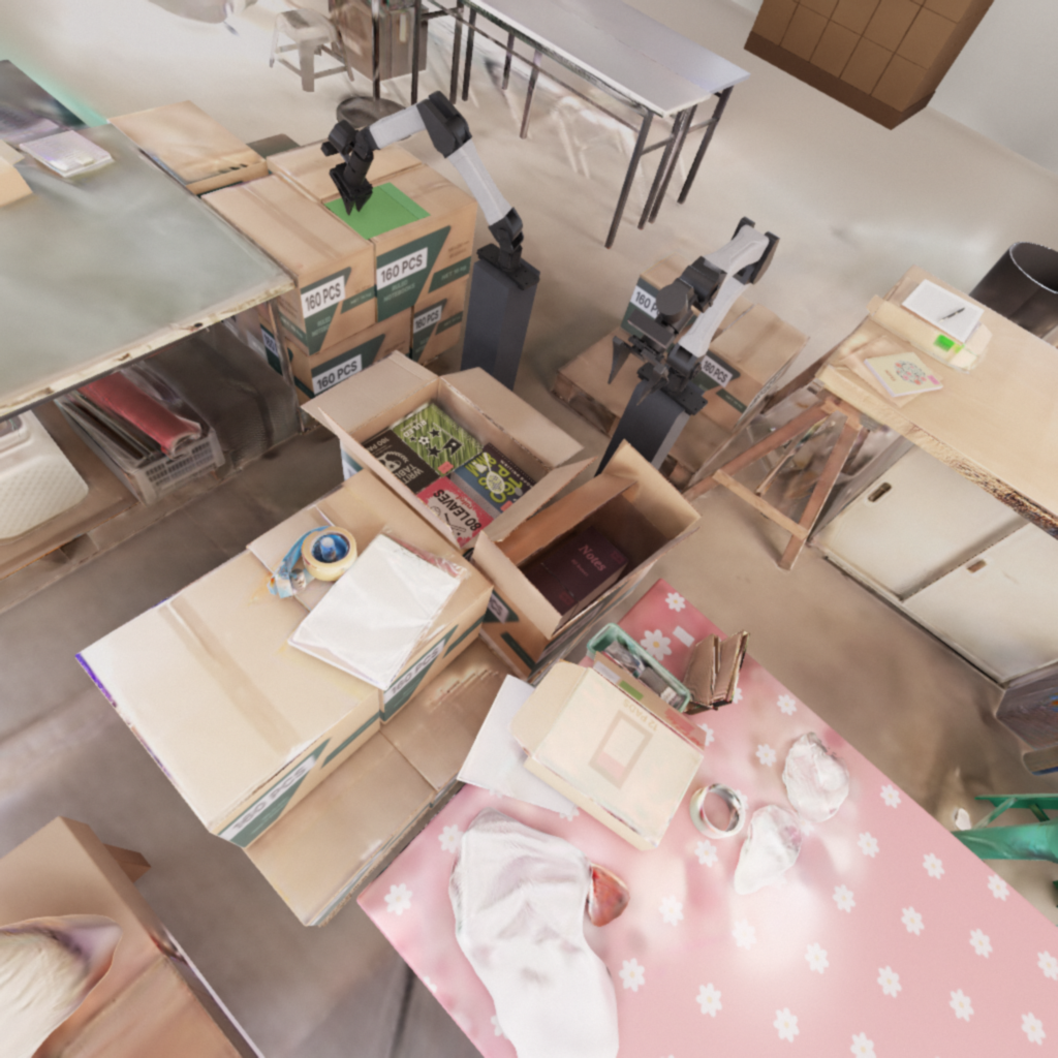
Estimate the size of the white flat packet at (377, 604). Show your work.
Real size ≈ 30.5 cm
Edge pixels: (335, 666), (418, 547)
Apparent size = √((418 − 335)² + (666 − 547)²) = 145 px
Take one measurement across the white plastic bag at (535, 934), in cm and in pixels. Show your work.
Real size ≈ 19.2 cm
Edge pixels: (461, 948), (582, 926)
Apparent size = √((582 − 461)² + (948 − 926)²) = 123 px
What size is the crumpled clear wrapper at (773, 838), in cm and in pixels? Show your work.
Real size ≈ 15.7 cm
Edge pixels: (757, 890), (783, 808)
Apparent size = √((783 − 757)² + (890 − 808)²) = 86 px
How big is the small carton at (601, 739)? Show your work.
Real size ≈ 31.9 cm
Edge pixels: (535, 690), (681, 798)
Apparent size = √((681 − 535)² + (798 − 690)²) = 182 px
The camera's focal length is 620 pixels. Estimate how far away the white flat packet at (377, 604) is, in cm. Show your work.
Depth = focal length × real size ÷ apparent size = 620 × 30.5 ÷ 145 = 130.4 cm
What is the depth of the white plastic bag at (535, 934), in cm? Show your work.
Depth = focal length × real size ÷ apparent size = 620 × 19.2 ÷ 123 = 96.8 cm
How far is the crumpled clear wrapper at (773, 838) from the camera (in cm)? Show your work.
Depth = focal length × real size ÷ apparent size = 620 × 15.7 ÷ 86 = 113.2 cm
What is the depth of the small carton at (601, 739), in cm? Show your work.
Depth = focal length × real size ÷ apparent size = 620 × 31.9 ÷ 182 = 108.7 cm
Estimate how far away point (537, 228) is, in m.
3.40
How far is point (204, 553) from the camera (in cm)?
204.5
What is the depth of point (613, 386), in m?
2.64
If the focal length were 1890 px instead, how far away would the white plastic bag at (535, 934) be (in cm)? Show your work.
Depth = focal length × real size ÷ apparent size = 1890 × 19.2 ÷ 123 = 295.0 cm
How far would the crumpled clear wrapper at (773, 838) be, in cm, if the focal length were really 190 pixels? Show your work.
Depth = focal length × real size ÷ apparent size = 190 × 15.7 ÷ 86 = 34.7 cm
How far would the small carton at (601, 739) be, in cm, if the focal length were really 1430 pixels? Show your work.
Depth = focal length × real size ÷ apparent size = 1430 × 31.9 ÷ 182 = 250.6 cm
